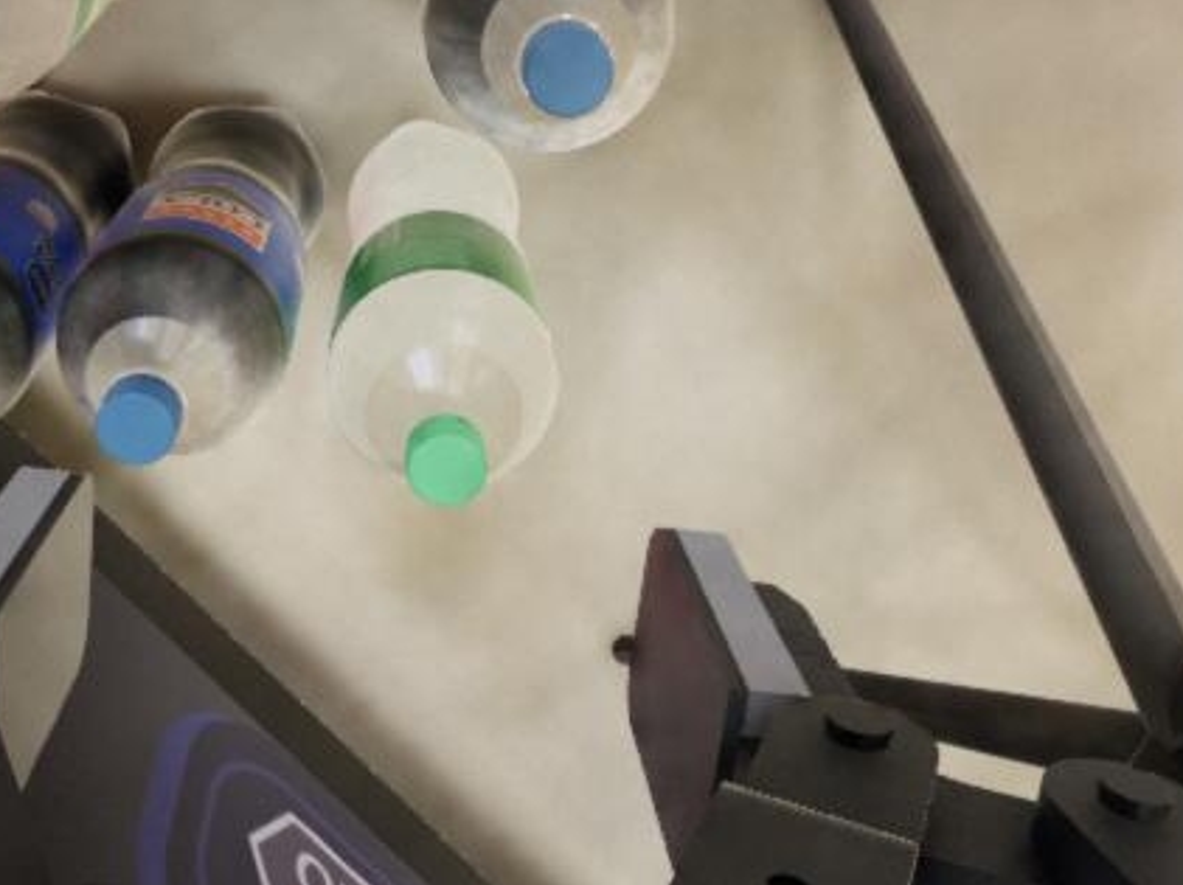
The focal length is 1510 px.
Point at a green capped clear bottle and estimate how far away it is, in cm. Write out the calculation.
Pixel: (422, 341)
Edge pixels: (337, 303), (541, 303)
Apparent size = 541 − 337 = 204 px
Actual size ≈ 8.3 cm
Distance = focal length × actual size / apparent size = 1510 × 8.3 / 204 = 61.4 cm
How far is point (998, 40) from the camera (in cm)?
82.3
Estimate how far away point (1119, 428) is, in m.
0.908
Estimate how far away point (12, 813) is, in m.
0.084
